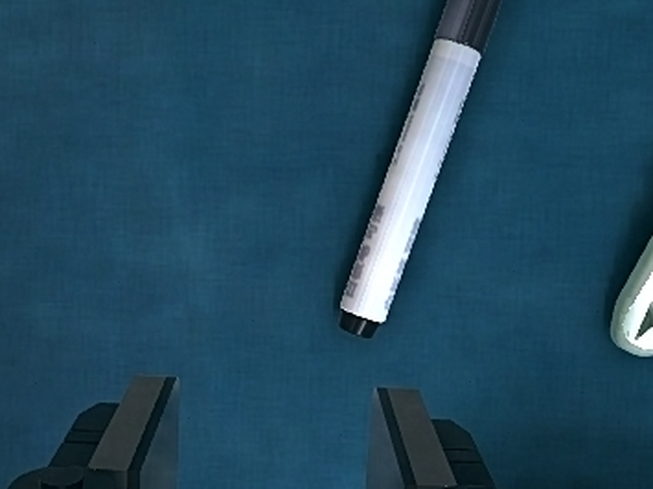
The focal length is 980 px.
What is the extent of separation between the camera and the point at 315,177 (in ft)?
1.161

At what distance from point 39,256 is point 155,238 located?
0.043 m

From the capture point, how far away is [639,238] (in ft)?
1.182

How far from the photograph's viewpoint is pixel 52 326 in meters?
0.353

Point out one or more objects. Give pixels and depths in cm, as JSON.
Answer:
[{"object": "white marker", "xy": [378, 245], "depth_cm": 33.9}]

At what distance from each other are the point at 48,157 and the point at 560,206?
18.5cm

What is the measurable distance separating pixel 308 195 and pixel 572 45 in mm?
108

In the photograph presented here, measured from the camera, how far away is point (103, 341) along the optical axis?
354mm

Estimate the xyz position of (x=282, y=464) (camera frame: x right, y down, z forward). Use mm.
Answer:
(-16, 81, 360)

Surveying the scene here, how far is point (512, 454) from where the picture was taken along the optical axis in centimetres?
36.3

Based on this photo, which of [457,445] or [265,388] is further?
[265,388]

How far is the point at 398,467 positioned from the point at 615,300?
10.06 inches

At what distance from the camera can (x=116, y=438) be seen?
0.416 ft

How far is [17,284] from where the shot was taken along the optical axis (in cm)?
35.1

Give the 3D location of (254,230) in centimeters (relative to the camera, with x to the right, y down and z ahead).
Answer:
(-2.6, -0.5, 35.4)

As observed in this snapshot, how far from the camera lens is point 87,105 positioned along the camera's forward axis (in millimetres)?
349

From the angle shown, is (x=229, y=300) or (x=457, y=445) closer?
(x=457, y=445)
